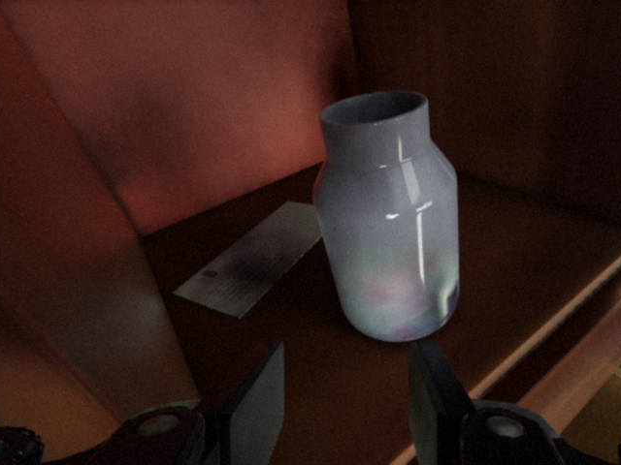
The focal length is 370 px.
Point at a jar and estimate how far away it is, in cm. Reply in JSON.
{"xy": [389, 224], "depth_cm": 19.2}
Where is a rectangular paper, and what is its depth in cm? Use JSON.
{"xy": [279, 242], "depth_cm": 37.1}
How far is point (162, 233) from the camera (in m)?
0.430
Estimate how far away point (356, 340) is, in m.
0.255
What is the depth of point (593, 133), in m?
0.298
